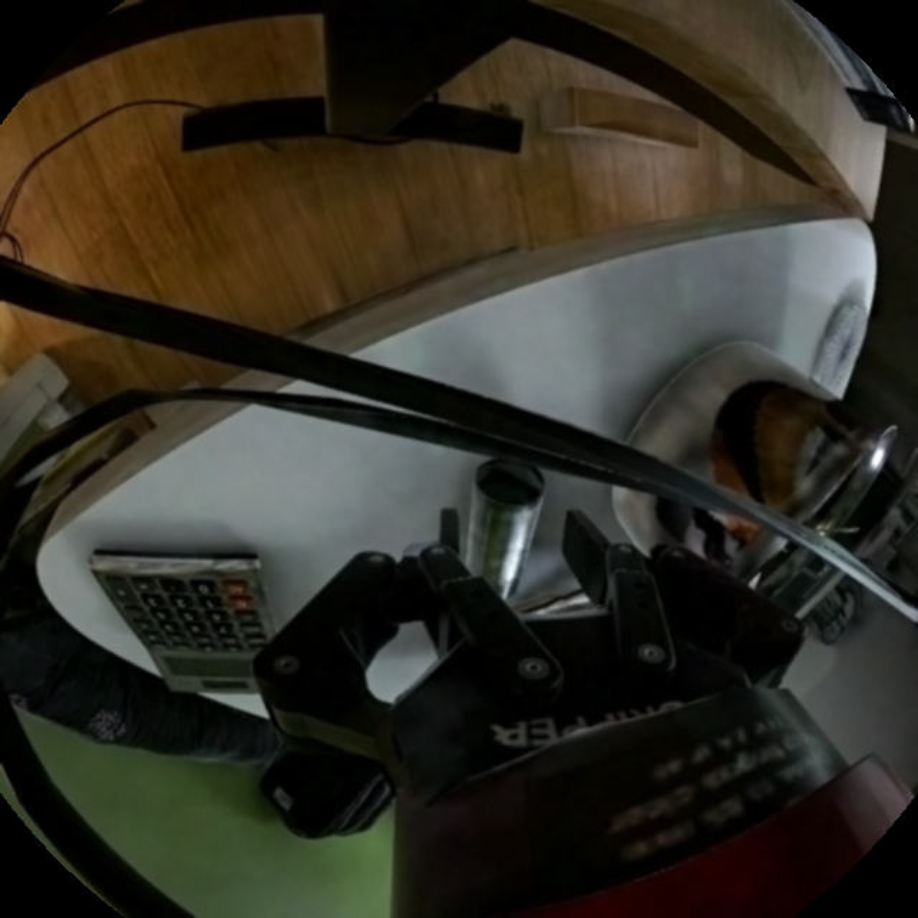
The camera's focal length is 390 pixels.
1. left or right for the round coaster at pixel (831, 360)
right
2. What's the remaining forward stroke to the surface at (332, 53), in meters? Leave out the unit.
0.054
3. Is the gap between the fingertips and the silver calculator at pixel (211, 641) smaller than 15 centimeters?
No
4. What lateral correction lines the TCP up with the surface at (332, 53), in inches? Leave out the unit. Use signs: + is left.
4.0
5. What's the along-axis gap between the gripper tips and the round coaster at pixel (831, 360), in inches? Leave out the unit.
2.7
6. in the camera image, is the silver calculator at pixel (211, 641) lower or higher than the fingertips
Lower
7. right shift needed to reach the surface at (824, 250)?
Yes
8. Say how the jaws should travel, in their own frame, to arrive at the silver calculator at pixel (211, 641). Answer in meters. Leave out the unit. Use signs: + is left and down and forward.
(0.175, 0.086, 0.006)
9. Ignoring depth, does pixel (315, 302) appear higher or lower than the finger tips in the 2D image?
Higher
